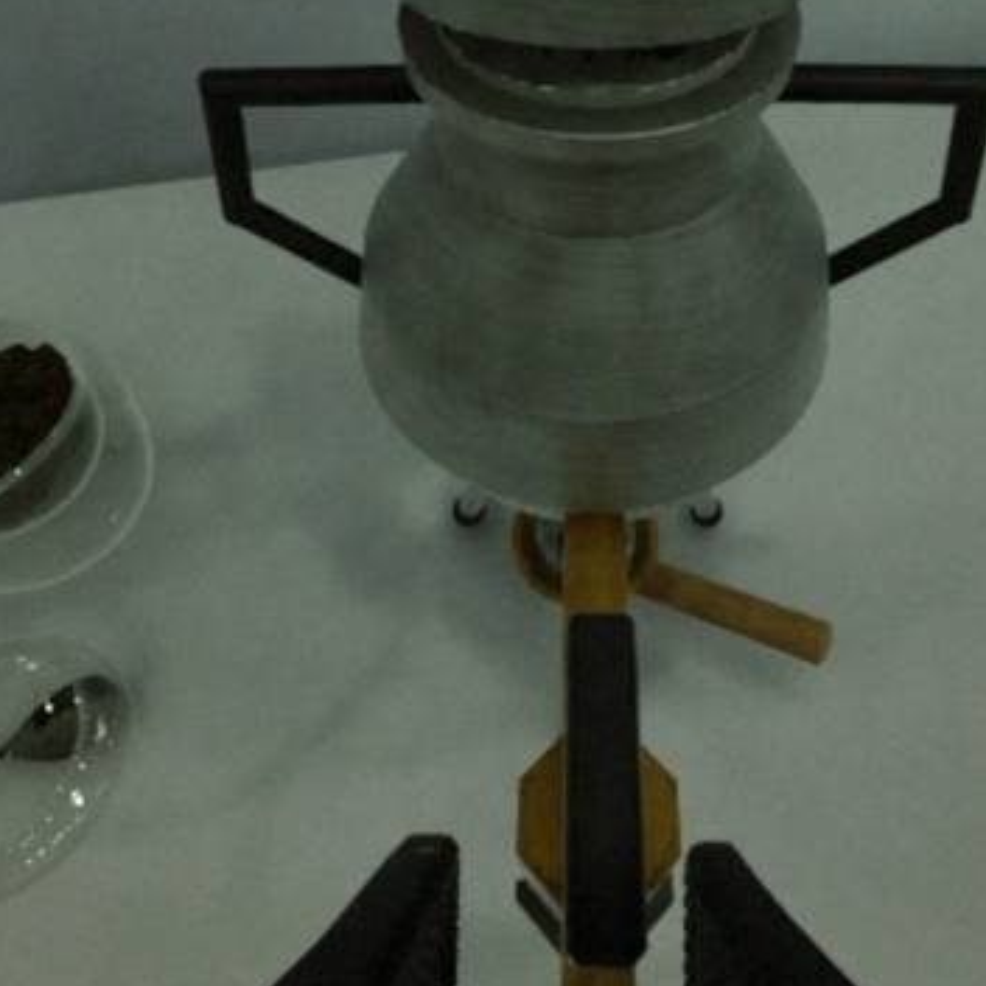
Prompt: does the gripper need to shift left to line up with the wooden-handled container at 645,570
Return a boolean.
Response: false

Prompt: If I want the fingers aimed exactly at the clear coffee cup at 99,469, how do I shift them without going forward?
Response: left by 17.0 cm and up by 1.6 cm

Prompt: Left or right of the gripper: the silver metal pot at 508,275?
Response: left

